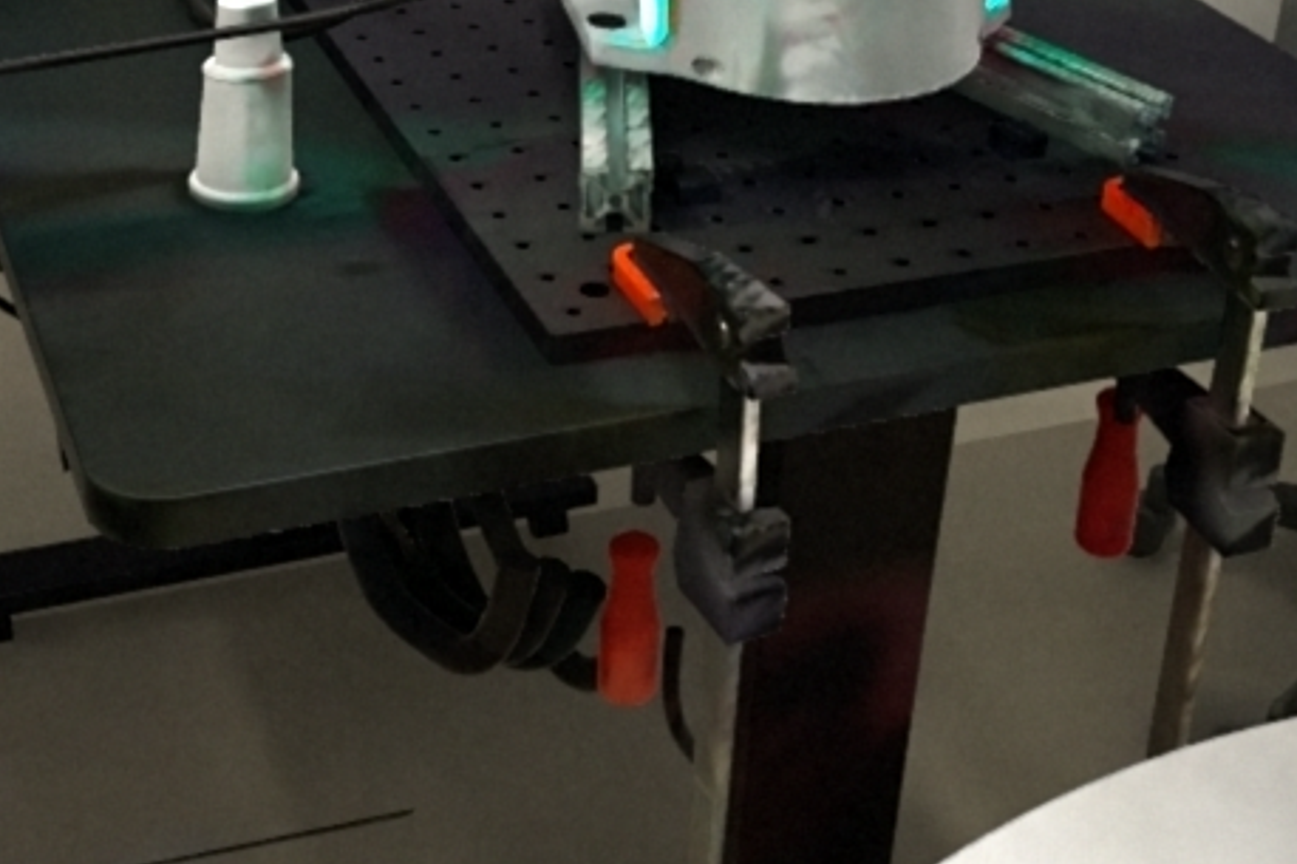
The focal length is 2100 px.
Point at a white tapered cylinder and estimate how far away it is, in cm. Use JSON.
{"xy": [244, 134], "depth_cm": 77.5}
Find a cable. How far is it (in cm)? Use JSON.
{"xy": [480, 652], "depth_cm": 82.6}
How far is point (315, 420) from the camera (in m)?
0.667
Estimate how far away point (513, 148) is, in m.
0.822
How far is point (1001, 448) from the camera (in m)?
2.298
